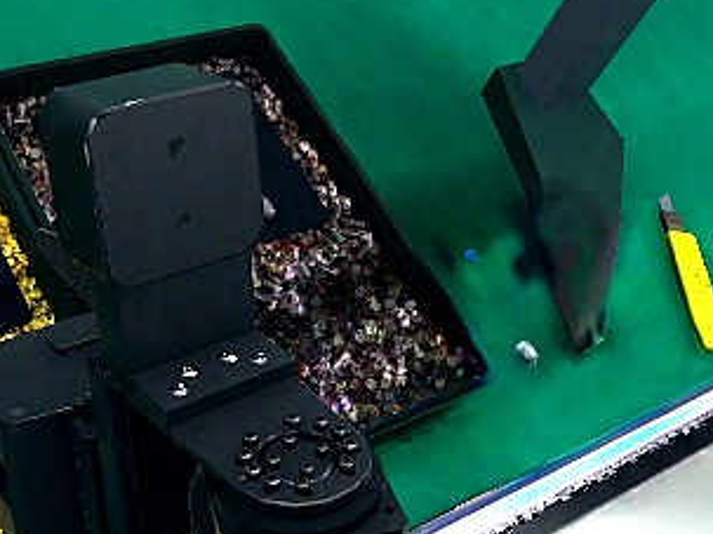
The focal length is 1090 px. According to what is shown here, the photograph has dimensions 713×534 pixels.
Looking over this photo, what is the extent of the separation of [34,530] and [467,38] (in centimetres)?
50.5

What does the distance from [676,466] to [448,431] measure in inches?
9.81

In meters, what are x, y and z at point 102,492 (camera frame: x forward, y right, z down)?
(0.316, -0.075, 0.066)

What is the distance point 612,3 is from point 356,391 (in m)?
0.273

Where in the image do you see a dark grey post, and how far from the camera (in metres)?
(577, 271), 0.637 metres

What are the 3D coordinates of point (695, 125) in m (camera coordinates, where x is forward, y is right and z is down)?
(0.771, 0.236, -0.098)

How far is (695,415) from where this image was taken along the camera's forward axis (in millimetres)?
617

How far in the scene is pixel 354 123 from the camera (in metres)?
0.657

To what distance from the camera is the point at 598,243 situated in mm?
652

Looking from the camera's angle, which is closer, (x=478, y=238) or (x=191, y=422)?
(x=191, y=422)

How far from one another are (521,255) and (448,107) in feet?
0.376

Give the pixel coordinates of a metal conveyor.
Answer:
[490, 518]

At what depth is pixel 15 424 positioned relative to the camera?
1.018 ft

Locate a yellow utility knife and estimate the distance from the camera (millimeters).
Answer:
[688,285], 662 millimeters

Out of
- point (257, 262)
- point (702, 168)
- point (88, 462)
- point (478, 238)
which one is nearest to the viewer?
point (88, 462)

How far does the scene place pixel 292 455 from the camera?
25.7 centimetres

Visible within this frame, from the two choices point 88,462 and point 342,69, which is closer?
point 88,462

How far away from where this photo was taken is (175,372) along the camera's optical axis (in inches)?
10.89

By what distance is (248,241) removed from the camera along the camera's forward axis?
0.923ft

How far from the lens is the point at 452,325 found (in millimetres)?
555
